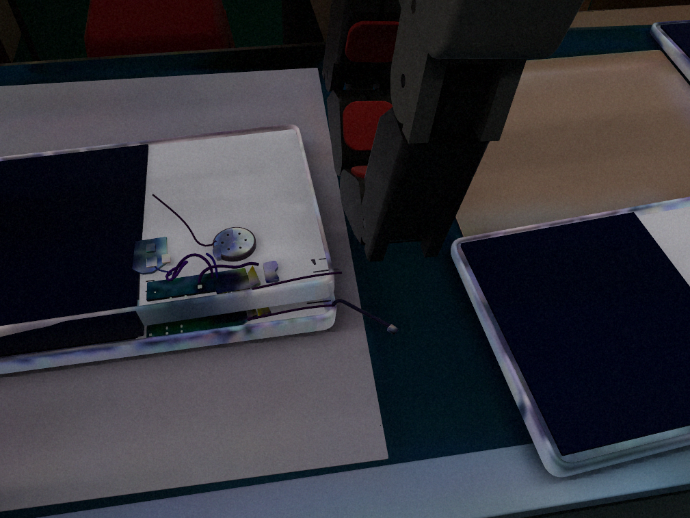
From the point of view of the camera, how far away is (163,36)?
1.058 metres

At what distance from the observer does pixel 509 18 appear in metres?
0.204

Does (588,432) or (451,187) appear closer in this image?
(451,187)

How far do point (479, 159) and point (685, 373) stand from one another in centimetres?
18.6

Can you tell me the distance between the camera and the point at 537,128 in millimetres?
495

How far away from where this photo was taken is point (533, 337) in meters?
0.363

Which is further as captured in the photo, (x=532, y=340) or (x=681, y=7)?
(x=681, y=7)

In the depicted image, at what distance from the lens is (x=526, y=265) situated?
39.9cm

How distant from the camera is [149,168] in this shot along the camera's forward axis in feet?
1.409

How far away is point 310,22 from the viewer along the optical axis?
83.0 cm

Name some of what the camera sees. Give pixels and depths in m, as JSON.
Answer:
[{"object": "blue-white rectangular panel", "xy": [236, 207], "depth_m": 0.403}]

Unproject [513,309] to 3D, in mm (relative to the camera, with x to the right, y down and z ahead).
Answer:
(103, 31, 376)

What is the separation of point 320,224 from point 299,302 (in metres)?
0.054

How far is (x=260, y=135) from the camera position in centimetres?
45.6

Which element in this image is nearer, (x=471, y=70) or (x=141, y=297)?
(x=471, y=70)

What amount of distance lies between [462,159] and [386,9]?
12.0 centimetres

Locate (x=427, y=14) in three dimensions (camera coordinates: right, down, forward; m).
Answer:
(0.029, -0.087, 0.221)

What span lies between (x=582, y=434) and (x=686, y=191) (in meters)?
0.233
